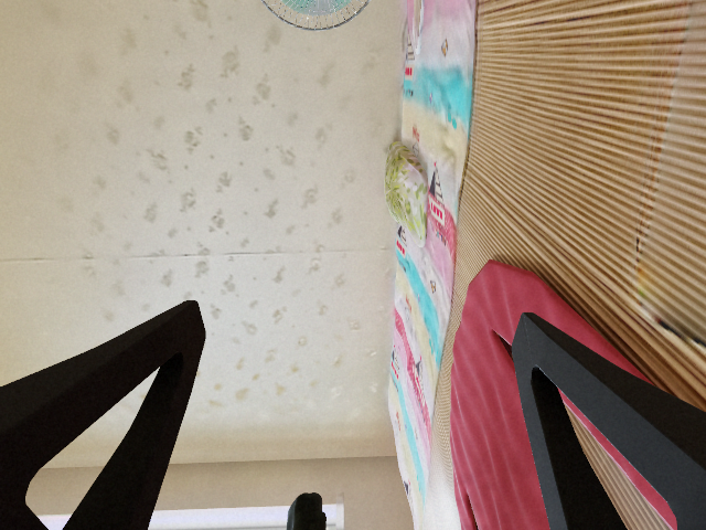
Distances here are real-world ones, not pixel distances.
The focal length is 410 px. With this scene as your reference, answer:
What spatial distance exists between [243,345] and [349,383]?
0.540 m

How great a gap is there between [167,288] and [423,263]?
43.70 inches

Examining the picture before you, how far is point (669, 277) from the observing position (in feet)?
1.026

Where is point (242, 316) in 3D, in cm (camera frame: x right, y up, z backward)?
(-48.7, -22.5, -181.4)

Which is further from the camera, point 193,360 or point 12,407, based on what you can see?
point 193,360

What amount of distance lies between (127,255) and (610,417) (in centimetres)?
186.1

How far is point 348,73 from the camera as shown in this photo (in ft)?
4.566

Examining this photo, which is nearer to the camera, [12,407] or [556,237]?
[12,407]

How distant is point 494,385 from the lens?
2.042 ft

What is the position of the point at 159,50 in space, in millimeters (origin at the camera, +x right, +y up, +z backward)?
(-631, 699, -1345)

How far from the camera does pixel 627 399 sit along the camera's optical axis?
2.74 inches

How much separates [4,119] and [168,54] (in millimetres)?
630

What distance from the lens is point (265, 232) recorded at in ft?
5.382

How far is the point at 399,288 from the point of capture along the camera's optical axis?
63.26 inches

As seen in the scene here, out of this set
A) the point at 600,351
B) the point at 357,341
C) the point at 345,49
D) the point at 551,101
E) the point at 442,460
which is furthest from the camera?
the point at 357,341

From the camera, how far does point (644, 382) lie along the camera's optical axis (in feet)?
0.247

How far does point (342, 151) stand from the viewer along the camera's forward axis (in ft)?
4.947
